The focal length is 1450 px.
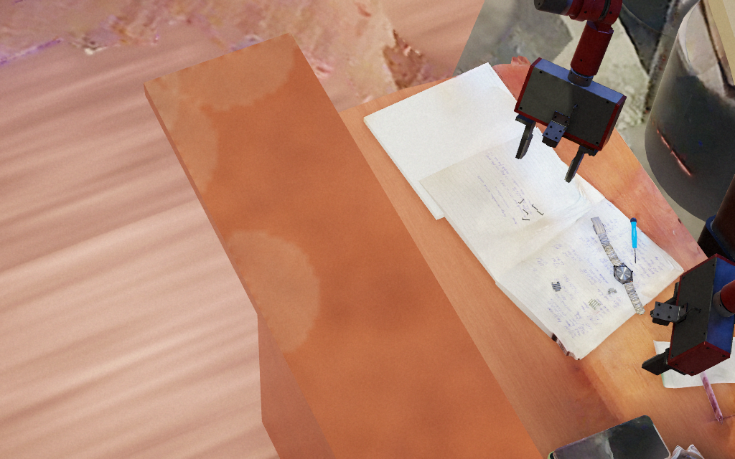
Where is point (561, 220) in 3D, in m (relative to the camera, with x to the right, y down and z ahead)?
(0.314, -0.014, 2.341)

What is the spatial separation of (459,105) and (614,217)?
1.086 feet

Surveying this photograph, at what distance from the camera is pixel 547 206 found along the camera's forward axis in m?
2.347

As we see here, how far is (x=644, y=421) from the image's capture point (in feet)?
7.007

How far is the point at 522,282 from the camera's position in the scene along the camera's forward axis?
226.9 centimetres

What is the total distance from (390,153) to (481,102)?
193mm

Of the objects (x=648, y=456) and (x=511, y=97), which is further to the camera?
(x=511, y=97)

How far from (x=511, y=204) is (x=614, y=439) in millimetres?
434

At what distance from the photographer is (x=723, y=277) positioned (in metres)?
2.004

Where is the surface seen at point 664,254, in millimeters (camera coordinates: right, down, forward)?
(475, 41, 2317)

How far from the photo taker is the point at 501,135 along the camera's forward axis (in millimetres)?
2432

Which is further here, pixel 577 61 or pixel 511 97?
pixel 511 97

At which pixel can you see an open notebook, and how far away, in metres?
(484, 207), 2.337 metres

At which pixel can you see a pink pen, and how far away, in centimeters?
(718, 415), 216.9 centimeters

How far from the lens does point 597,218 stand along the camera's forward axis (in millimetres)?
2340

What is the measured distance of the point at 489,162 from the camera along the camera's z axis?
2392 mm

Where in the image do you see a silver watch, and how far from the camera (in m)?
[619, 274], 2.290 m

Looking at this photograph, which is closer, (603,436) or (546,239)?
(603,436)

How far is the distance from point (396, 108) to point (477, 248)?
12.14 inches

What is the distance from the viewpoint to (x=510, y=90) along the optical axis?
249.7 cm
